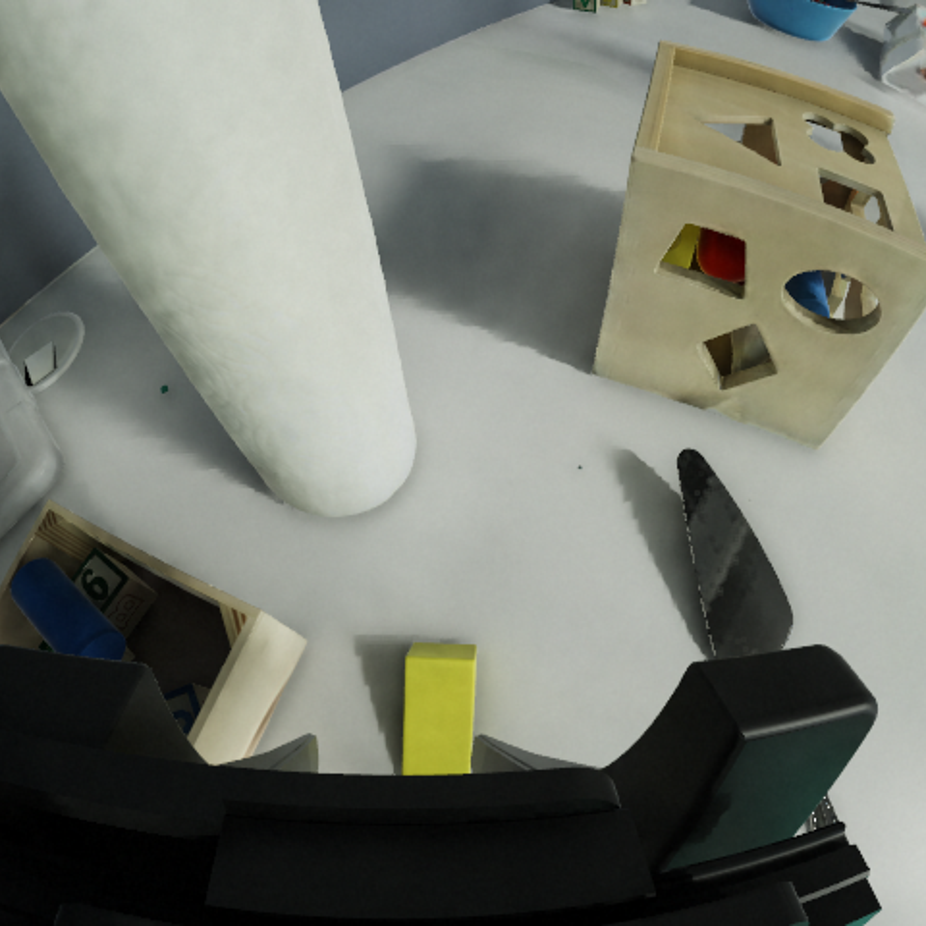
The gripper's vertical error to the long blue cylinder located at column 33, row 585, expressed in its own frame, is 1.6 cm down.
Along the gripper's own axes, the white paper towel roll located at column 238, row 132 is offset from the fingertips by 3.7 cm to the left, 15.2 cm up and 3.7 cm forward.
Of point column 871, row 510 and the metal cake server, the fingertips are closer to the metal cake server.
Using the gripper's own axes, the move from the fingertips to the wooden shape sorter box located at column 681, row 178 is 10.9 cm to the right, 15.3 cm up and 11.0 cm forward.
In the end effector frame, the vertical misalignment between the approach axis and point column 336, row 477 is 2.0 cm up.
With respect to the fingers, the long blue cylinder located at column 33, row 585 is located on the left.
